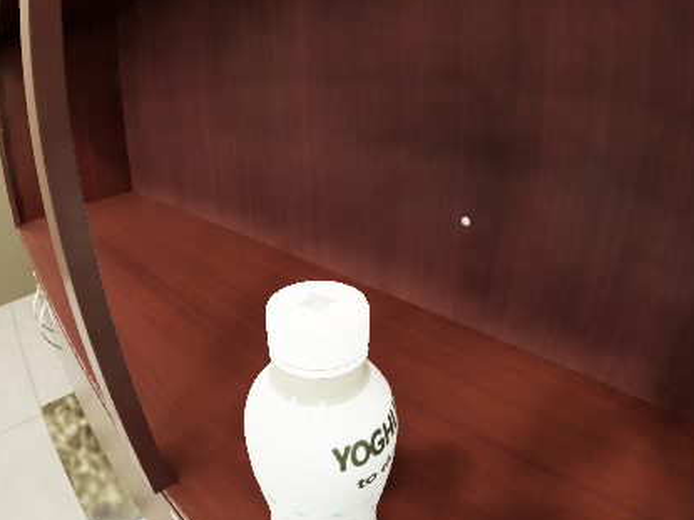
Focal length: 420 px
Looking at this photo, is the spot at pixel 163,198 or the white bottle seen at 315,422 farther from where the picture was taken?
The spot at pixel 163,198.
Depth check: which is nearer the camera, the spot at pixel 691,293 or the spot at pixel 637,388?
The spot at pixel 691,293.
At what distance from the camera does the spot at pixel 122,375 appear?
23 centimetres.
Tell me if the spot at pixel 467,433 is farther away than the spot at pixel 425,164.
No.
